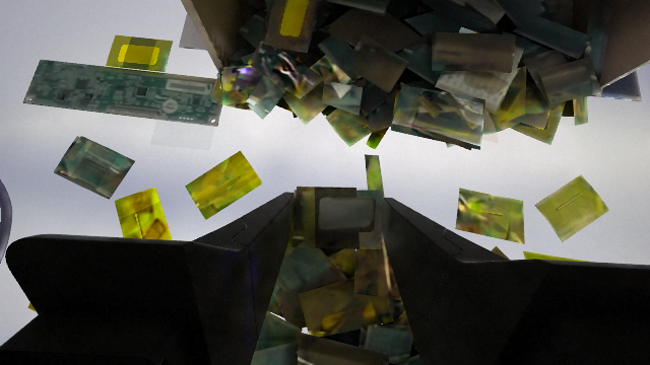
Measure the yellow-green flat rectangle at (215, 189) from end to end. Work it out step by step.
Physical size ≈ 4.2 cm
Edges: (195, 203), (251, 166)
Apparent size = √((251 − 195)² + (203 − 166)²) = 67 px
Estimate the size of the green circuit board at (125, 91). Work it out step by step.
Physical size ≈ 12.8 cm
Edges: (31, 80), (215, 102)
Apparent size = √((215 − 31)² + (102 − 80)²) = 185 px
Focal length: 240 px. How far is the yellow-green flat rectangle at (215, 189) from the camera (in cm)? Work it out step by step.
Distance from the camera = focal length × physical size ÷ apparent size = 240 × 4.2 ÷ 67 = 15.0 cm
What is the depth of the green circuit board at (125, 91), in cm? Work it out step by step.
Distance from the camera = focal length × physical size ÷ apparent size = 240 × 12.8 ÷ 185 = 16.6 cm
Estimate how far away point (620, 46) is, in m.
0.144
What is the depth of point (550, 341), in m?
0.039
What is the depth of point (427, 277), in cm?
7.0
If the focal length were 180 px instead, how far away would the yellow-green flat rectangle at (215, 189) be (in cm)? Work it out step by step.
Distance from the camera = focal length × physical size ÷ apparent size = 180 × 4.2 ÷ 67 = 11.3 cm
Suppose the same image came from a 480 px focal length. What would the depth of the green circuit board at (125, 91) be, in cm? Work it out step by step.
Distance from the camera = focal length × physical size ÷ apparent size = 480 × 12.8 ÷ 185 = 33.2 cm
